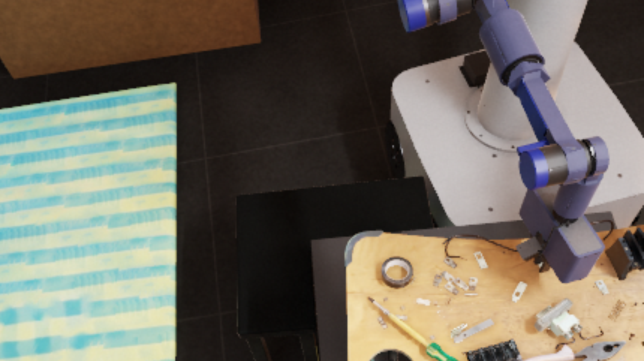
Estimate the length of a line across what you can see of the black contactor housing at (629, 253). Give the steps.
Real size ≈ 5.6 cm
Opposite edges: (621, 237), (637, 269)
Size in pixels = √((637 − 621)² + (269 − 237)²) = 36 px
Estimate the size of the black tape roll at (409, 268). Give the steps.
Real size ≈ 5.6 cm
Opposite edges: (380, 272), (412, 272)
Size in pixels = 412 − 380 = 32 px
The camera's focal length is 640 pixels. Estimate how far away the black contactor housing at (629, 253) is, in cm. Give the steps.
Depth = focal length × real size ÷ size in pixels = 640 × 5.6 ÷ 36 = 99.6 cm
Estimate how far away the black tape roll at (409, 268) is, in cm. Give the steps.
Depth = focal length × real size ÷ size in pixels = 640 × 5.6 ÷ 32 = 112.0 cm
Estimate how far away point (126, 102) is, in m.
2.381
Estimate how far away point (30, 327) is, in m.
1.970
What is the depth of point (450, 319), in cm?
108.2
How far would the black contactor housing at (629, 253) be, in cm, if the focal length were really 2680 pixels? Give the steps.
Depth = focal length × real size ÷ size in pixels = 2680 × 5.6 ÷ 36 = 416.9 cm
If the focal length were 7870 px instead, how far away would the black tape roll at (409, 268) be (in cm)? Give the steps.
Depth = focal length × real size ÷ size in pixels = 7870 × 5.6 ÷ 32 = 1377.2 cm
